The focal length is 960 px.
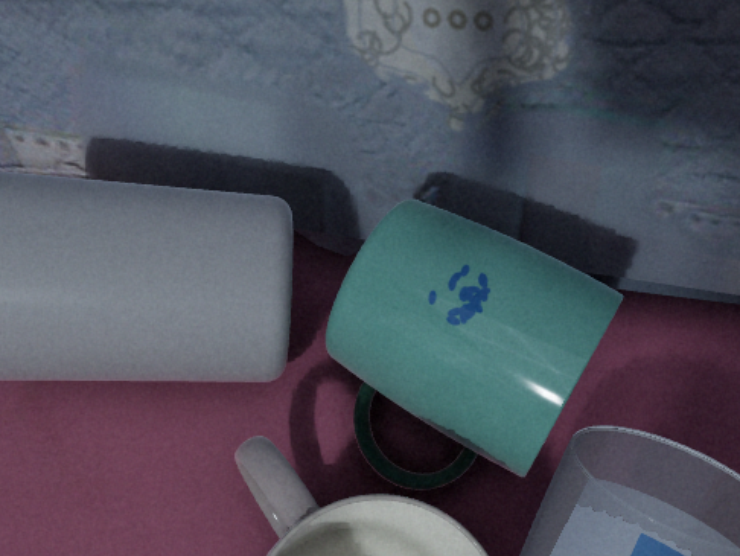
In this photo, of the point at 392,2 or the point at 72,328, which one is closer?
the point at 72,328

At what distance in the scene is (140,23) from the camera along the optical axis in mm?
413

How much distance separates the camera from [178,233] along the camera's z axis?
0.353 metres

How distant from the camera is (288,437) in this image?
0.404 meters

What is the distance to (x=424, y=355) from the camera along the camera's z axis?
0.345 meters

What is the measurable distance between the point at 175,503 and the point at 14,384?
86mm

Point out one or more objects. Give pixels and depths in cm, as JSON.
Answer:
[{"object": "plain white cup", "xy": [203, 268], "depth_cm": 35.0}, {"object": "teal green cup", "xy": [484, 381], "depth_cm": 33.8}, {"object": "clear glass", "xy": [641, 552], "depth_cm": 32.4}]

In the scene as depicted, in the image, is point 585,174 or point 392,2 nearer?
point 392,2

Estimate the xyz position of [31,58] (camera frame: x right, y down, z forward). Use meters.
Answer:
(-0.149, -0.096, 0.431)

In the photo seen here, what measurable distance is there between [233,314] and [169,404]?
0.245 feet

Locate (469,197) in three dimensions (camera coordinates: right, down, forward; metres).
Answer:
(0.045, -0.037, 0.440)

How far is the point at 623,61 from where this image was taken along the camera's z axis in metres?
0.390

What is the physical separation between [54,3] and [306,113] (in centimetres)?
11.4

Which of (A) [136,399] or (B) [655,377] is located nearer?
(A) [136,399]

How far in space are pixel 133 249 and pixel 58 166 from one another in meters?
0.144

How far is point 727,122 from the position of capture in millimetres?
399

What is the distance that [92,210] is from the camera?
0.353 m

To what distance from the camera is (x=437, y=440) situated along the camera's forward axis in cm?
39.8
